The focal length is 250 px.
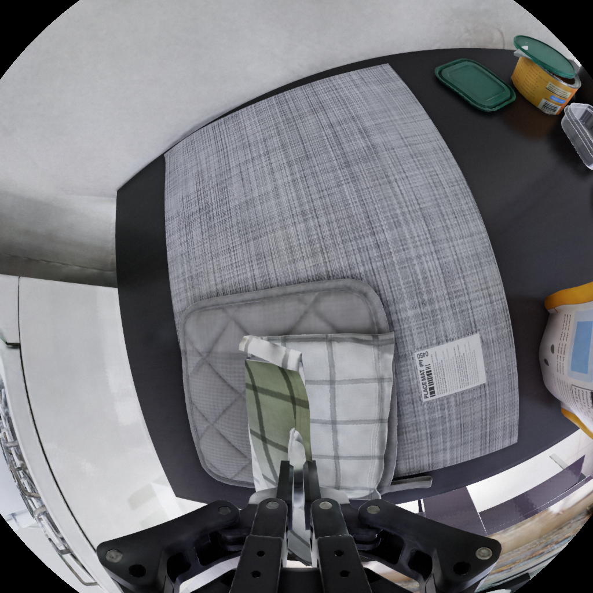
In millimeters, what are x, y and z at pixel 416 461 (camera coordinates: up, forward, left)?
(-151, 179, -109)

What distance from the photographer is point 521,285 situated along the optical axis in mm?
162

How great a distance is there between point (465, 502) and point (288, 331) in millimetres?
439

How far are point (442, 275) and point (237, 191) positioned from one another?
0.710ft

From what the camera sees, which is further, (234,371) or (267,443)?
(234,371)

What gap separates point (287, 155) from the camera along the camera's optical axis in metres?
0.236

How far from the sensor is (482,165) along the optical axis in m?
0.176

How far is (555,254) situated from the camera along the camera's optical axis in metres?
0.149

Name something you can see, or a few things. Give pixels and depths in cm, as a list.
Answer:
- green lid (468, 85): 17.2 cm

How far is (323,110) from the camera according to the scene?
0.744 ft

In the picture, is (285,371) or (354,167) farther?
(354,167)

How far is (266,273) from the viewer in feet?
0.764

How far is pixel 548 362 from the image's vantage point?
0.135 meters

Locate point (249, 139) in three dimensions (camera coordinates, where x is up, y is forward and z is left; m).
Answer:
(0.182, 0.252, 0.054)

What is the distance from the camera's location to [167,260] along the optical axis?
0.901 ft

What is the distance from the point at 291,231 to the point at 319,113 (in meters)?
0.144

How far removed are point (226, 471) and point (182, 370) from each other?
126 millimetres
